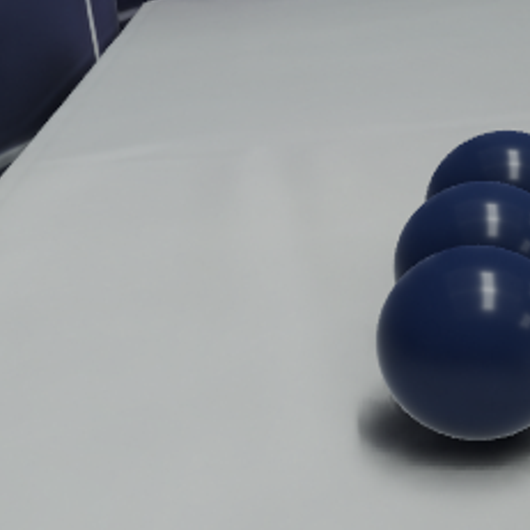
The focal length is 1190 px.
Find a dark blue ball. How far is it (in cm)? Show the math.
Position in the image: (446, 336)
Edge pixels: (477, 246), (477, 439)
Size in the image = 439 - 246 = 193 px
True size ~ 3.4 cm
Distance from the camera = focal length * true size / size in the image = 1190 * 3.4 / 193 = 21.0 cm
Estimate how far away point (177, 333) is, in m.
0.272
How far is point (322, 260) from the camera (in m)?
0.301
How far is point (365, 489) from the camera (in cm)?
20.6
